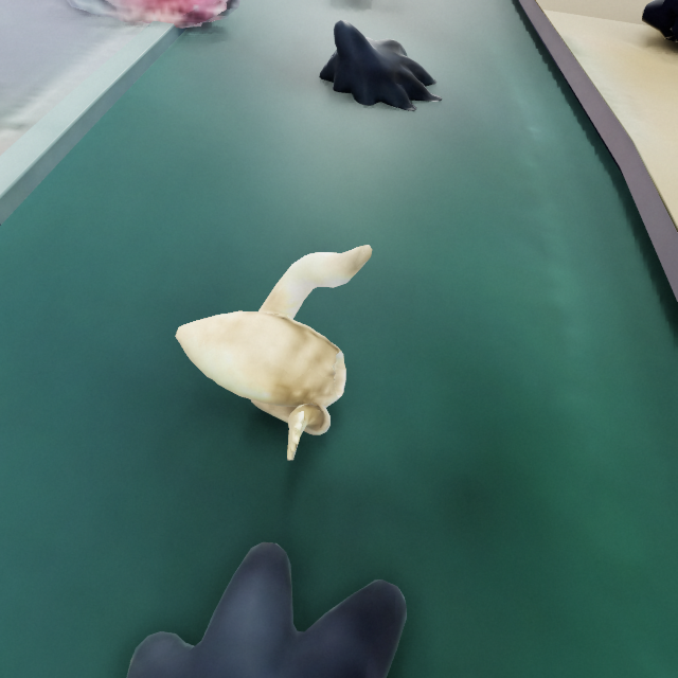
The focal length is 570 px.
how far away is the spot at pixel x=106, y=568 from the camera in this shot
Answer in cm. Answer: The spot at pixel x=106, y=568 has a depth from the camera of 21.7 centimeters.
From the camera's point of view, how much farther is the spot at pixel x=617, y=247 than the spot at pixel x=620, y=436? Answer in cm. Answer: Along the viewing axis, the spot at pixel x=617, y=247 lies beyond the spot at pixel x=620, y=436 by 13.4 centimeters.
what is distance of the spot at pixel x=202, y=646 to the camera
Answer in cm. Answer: The spot at pixel x=202, y=646 lies at roughly 17.0 centimeters from the camera.
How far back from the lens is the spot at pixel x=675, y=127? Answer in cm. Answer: From the lens, the spot at pixel x=675, y=127 is about 50.3 centimeters away.
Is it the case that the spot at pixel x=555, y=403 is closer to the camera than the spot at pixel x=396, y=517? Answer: No
